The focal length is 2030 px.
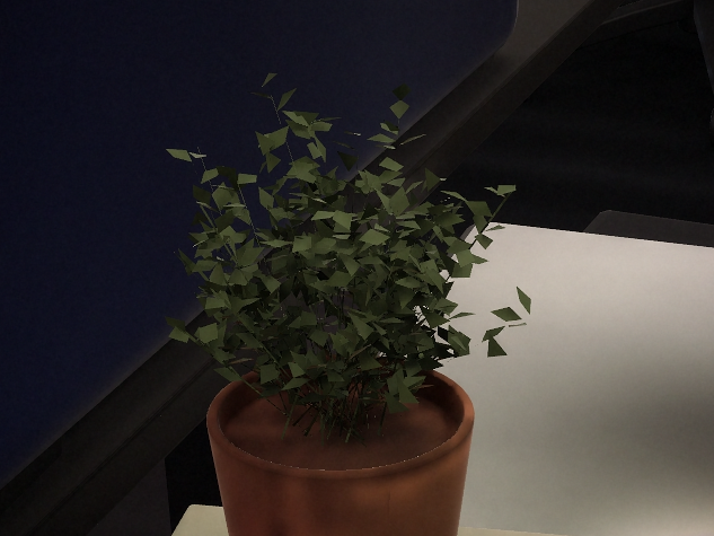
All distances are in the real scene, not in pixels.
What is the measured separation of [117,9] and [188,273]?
0.395 ft

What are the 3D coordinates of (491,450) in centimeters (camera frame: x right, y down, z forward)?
(3.9, 5.3, 59.2)

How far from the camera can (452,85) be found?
76.7 centimetres

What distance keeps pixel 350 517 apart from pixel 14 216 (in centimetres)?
12.6

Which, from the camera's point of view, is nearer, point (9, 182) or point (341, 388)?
point (341, 388)

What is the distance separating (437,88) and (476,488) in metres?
0.22

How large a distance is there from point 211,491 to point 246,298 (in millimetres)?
975

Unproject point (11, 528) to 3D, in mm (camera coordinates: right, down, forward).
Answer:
(-84, 63, 495)

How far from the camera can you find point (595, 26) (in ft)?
3.06

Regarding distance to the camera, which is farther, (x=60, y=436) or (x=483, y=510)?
(x=483, y=510)

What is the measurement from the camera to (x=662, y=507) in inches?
22.05

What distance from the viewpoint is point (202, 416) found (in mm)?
584

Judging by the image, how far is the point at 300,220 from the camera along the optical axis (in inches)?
17.40

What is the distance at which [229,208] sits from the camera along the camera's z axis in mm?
408

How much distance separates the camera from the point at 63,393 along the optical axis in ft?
1.67

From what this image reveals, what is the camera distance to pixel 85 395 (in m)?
0.52

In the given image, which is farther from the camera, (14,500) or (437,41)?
(437,41)

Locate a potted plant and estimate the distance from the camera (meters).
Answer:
[400, 438], 0.419 meters
